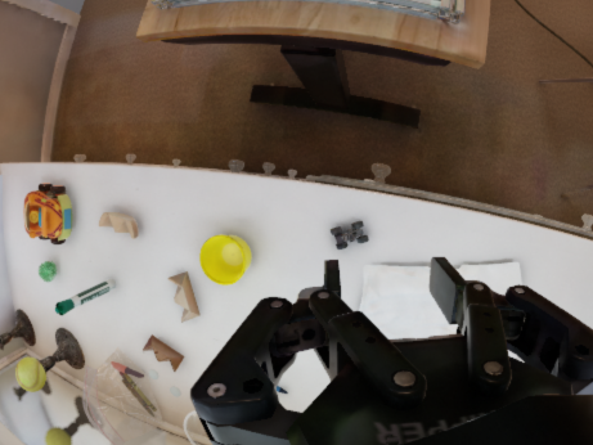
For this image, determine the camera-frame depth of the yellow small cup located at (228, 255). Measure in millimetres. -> 384 mm.
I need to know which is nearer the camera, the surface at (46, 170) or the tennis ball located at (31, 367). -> The tennis ball located at (31, 367).
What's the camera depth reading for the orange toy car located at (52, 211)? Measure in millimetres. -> 396 mm.
